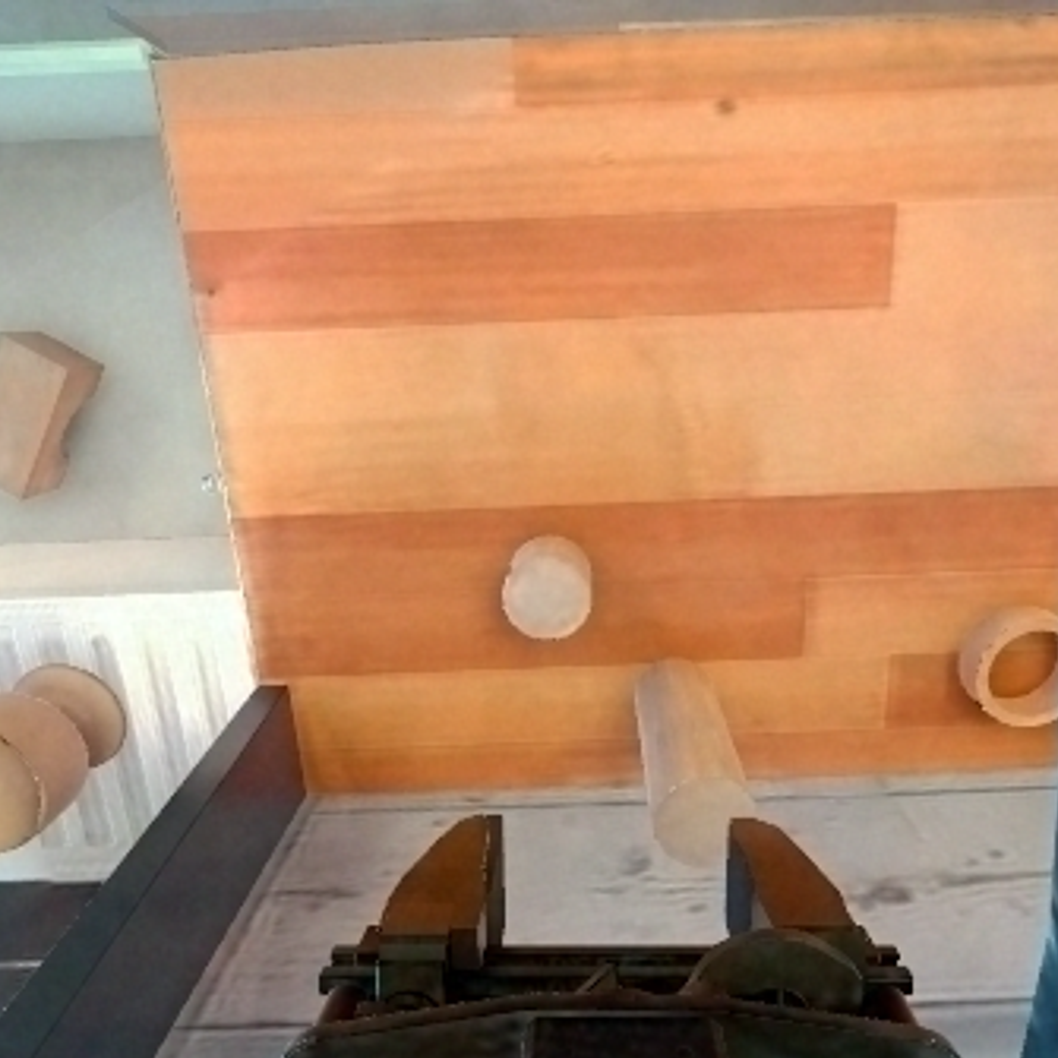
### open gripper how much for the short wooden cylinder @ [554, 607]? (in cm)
2.7 centimetres wide.

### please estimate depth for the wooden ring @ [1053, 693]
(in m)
Around 0.320 metres.

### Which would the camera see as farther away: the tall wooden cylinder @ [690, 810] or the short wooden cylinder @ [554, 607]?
That would be the short wooden cylinder.

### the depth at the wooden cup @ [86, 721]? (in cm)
The depth is 31.7 centimetres.

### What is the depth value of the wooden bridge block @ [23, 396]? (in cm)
35.2 centimetres from the camera.

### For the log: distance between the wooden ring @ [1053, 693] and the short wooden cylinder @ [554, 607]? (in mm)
They're about 184 millimetres apart.

